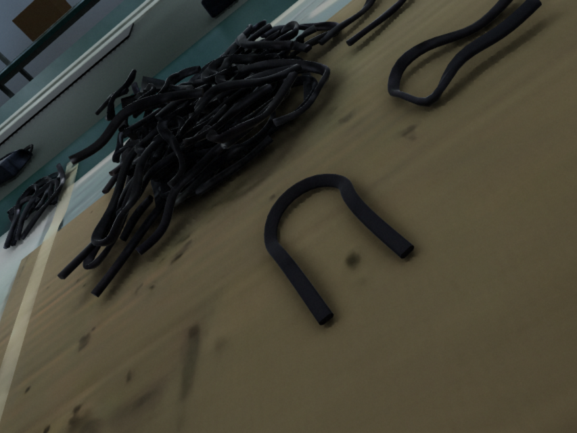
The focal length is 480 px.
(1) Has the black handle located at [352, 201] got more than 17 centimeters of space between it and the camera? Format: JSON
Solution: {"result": false}
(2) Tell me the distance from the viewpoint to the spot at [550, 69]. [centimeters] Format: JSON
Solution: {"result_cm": 12.0}
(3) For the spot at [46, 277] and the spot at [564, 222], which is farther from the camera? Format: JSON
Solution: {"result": "spot at [46, 277]"}
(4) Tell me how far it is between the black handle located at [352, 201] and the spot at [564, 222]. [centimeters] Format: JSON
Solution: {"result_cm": 4.7}
